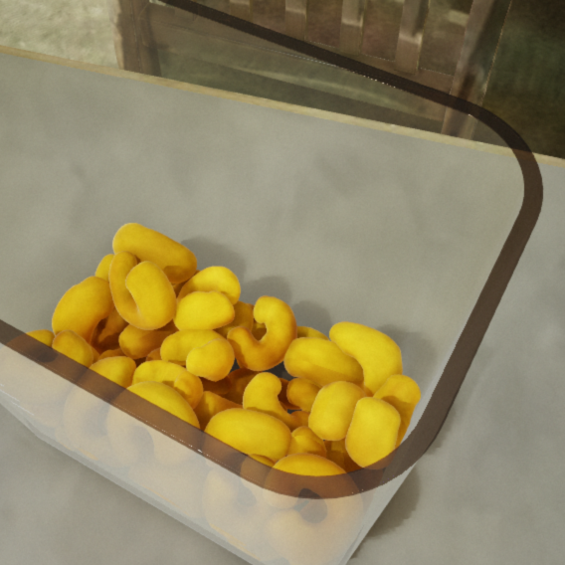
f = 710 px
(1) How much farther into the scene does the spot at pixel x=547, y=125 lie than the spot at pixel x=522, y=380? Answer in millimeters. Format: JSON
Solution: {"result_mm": 1082}
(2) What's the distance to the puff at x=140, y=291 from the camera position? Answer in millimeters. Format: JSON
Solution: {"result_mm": 255}
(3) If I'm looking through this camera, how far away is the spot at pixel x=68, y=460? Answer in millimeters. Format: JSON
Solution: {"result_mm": 279}
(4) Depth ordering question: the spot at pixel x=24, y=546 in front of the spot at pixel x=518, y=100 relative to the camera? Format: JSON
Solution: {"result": true}
